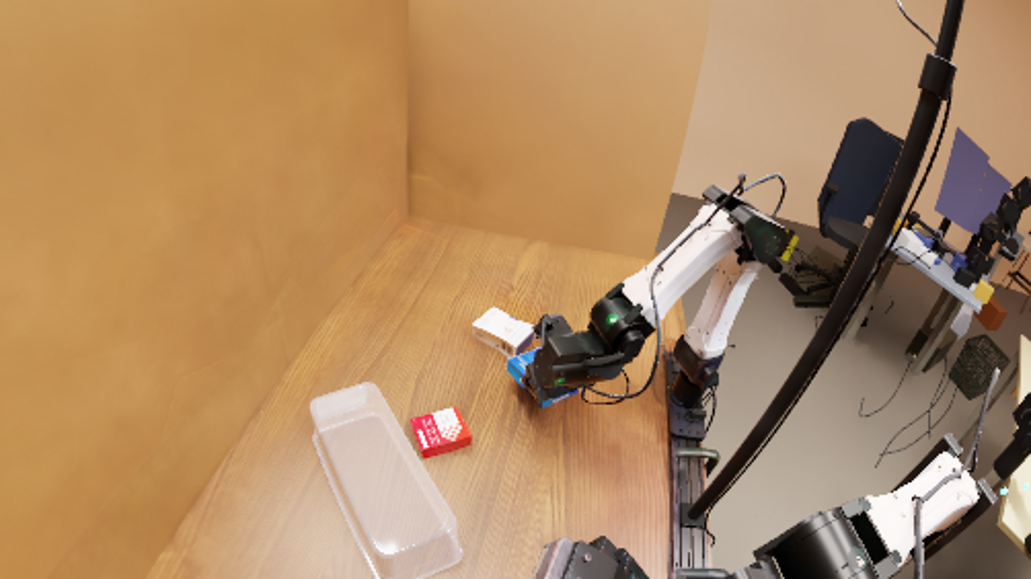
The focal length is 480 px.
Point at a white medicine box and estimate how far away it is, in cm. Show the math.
Position in the image: (498, 333)
Endpoints: (478, 320), (529, 345)
Size in pixels = √((529 - 478)² + (345 - 320)²) = 57 px
Physical size ≈ 11.8 cm
Distance from the camera = focal length · physical size / size in pixels = 480 · 11.8 / 57 = 99.4 cm
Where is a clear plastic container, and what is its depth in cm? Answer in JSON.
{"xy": [407, 543], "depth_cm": 52.8}
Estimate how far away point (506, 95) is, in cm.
116.7
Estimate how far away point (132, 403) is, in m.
0.48
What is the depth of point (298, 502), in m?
0.65
